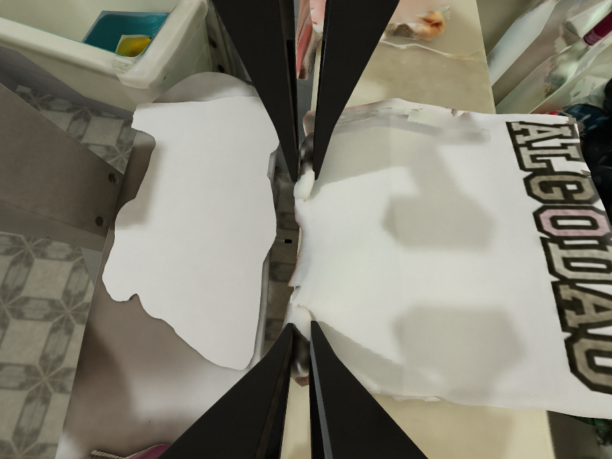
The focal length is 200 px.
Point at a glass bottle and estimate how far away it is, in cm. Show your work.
Position in the image: (557, 73)
Edges: (536, 68), (555, 91)
Apparent span = sqrt((555 - 536)^2 + (91 - 68)^2) = 30 px
Real span: about 8.0 cm
Distance = focal length * real span / apparent span = 200 * 8.0 / 30 = 53.3 cm
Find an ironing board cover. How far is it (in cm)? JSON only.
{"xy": [118, 408], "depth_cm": 39.0}
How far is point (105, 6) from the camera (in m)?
0.783
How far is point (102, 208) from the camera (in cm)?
51.1
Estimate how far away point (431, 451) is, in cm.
11.9
